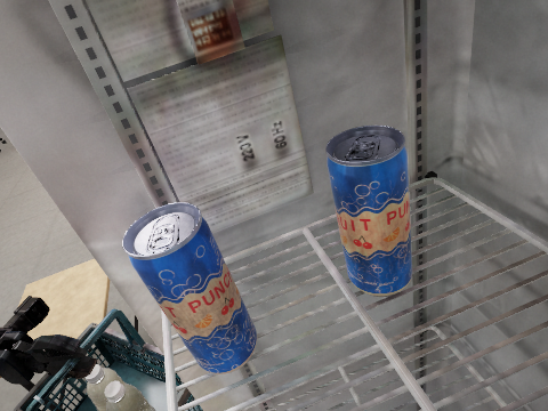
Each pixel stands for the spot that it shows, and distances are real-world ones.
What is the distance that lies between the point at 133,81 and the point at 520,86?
0.322 meters

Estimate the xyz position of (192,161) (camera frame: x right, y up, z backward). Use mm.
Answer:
(-75, 40, -324)

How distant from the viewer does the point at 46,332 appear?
102.9cm

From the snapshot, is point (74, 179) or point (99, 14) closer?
point (99, 14)

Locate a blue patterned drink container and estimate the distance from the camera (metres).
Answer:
[363,186], 0.234 metres

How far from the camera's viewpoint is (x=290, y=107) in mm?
328

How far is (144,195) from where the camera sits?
0.327m

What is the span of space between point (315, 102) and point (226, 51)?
0.096 metres

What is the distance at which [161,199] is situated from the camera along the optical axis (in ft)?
1.080

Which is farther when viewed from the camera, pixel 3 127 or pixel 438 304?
pixel 438 304

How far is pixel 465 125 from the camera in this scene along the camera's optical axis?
1.279ft

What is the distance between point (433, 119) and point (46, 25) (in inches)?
14.20

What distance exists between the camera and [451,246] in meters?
0.497

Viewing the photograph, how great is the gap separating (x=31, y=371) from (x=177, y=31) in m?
0.647

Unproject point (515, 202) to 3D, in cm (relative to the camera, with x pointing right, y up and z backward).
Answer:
(23.8, 0.3, -36.6)

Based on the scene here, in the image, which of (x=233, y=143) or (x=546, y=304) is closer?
(x=233, y=143)

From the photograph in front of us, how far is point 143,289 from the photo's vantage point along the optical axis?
1.242 ft

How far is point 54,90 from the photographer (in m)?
0.262
